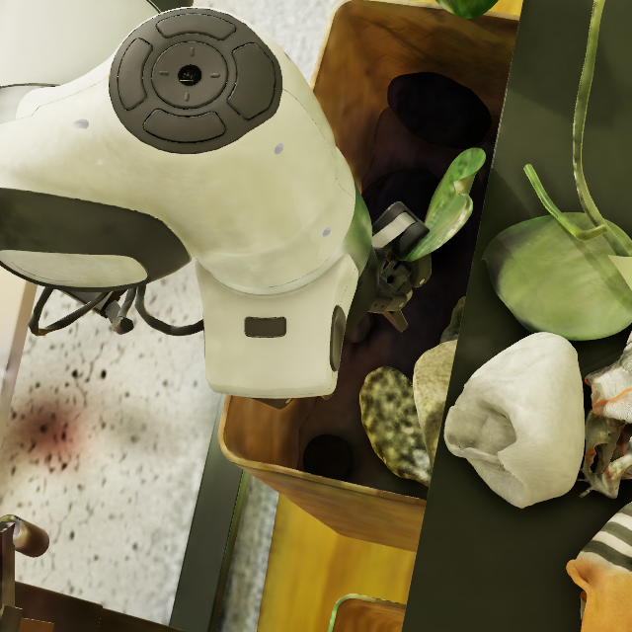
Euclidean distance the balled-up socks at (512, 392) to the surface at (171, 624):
1.6 m.
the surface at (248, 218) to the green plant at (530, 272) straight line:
0.2 m.
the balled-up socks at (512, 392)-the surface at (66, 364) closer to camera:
The balled-up socks at (512, 392).
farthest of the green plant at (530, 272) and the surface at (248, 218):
The green plant at (530, 272).
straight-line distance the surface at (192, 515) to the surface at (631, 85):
1.6 m.
